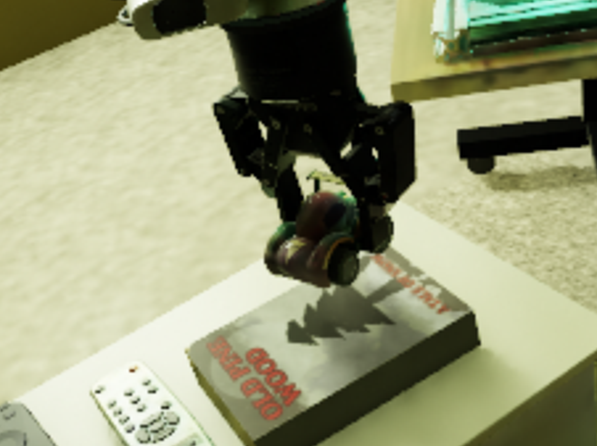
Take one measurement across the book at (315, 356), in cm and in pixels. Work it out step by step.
True size ≈ 17.3 cm
Opposite edges: (221, 414), (437, 282)
Apparent size = sqrt((437 - 221)^2 + (414 - 282)^2) = 253 px
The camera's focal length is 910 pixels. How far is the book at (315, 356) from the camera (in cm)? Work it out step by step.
Depth = focal length * true size / apparent size = 910 * 17.3 / 253 = 62.2 cm
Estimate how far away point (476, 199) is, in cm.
201.4
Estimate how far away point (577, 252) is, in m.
1.793
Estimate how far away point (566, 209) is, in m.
1.909
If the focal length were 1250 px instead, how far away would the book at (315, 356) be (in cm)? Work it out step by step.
Depth = focal length * true size / apparent size = 1250 * 17.3 / 253 = 85.5 cm
